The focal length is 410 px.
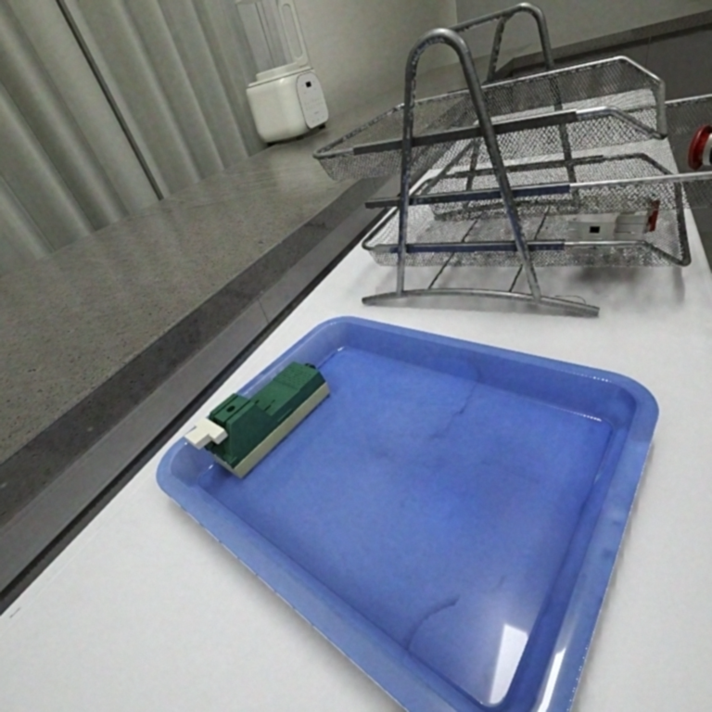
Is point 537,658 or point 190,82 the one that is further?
point 190,82

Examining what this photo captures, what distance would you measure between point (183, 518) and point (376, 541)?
16.5 centimetres

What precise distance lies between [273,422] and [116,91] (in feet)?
3.22

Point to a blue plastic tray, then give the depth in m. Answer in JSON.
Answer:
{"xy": [477, 593], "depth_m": 0.232}

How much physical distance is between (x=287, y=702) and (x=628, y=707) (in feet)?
0.54

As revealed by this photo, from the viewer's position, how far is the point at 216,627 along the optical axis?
0.26 meters

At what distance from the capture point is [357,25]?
1740mm

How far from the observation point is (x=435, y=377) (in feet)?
1.26

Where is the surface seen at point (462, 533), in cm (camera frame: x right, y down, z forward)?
(6.8, 11.4, 26.1)

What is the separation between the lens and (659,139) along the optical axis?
0.32 metres

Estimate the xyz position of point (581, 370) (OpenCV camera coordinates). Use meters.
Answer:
(0.171, 0.011, 0.308)

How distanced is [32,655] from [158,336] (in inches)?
9.82

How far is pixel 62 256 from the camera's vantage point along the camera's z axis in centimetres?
76.6

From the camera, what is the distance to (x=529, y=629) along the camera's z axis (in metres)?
0.21

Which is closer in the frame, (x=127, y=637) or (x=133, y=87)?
(x=127, y=637)

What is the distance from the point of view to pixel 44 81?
79.2 centimetres

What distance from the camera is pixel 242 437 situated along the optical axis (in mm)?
332
